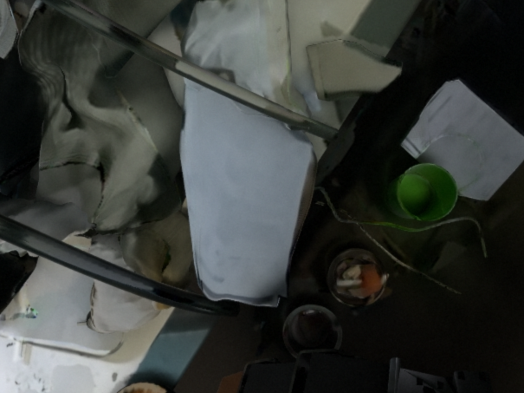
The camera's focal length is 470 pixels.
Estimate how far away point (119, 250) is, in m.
0.366
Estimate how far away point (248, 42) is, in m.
0.372
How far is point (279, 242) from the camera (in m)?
0.376
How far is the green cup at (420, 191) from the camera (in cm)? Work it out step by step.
Physical size ≈ 10.6 cm
Edge pixels: (388, 186), (457, 197)
Apparent size = √((457 − 388)² + (197 − 186)²) = 70 px
Distance = focal length × physical size / apparent size = 470 × 10.6 / 70 = 71.2 cm
